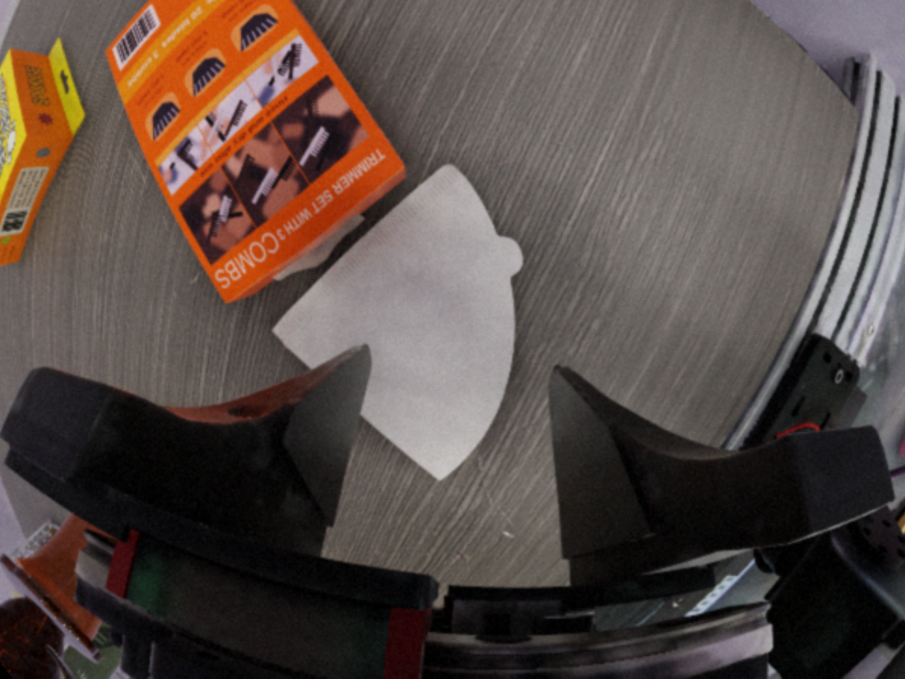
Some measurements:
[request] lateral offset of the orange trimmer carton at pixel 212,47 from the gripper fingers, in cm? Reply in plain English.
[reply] The left/right displacement of the orange trimmer carton at pixel 212,47 relative to the tool tip is 11.8 cm left.
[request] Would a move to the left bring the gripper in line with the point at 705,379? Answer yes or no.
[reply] no
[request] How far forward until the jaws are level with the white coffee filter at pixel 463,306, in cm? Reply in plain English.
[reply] Depth-wise, along the approach, the white coffee filter at pixel 463,306 lies in front of the fingers by 3.6 cm.
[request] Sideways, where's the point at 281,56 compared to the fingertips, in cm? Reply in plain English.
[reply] The off-center distance of the point at 281,56 from the gripper centerline is 8.0 cm left.
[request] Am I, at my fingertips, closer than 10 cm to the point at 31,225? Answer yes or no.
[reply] no
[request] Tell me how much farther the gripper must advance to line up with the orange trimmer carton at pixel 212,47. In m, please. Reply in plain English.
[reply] The gripper's remaining advance to be level with the orange trimmer carton at pixel 212,47 is 0.086 m.
